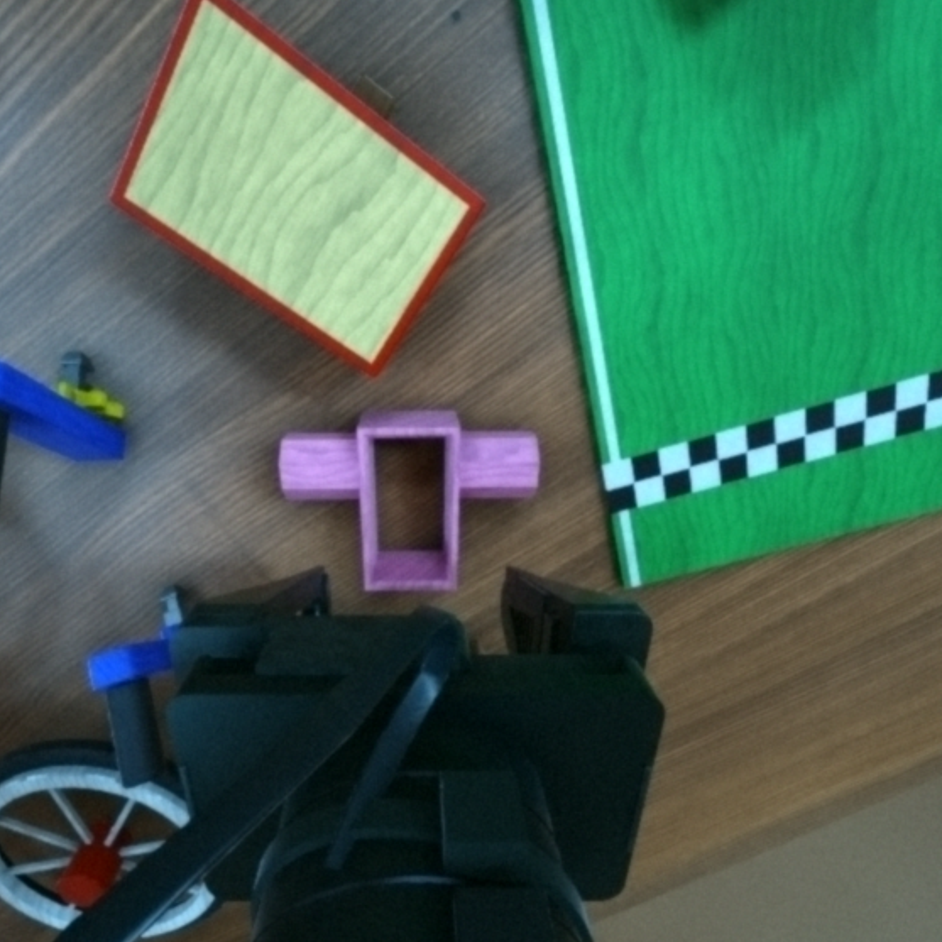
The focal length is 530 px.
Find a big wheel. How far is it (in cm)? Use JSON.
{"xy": [105, 865], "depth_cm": 26.7}
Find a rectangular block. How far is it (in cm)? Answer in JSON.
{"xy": [247, 208], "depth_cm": 15.9}
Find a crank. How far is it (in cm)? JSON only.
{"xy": [137, 721], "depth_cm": 20.5}
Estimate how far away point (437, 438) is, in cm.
23.7
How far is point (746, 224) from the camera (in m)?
0.200
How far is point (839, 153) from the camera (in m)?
0.191
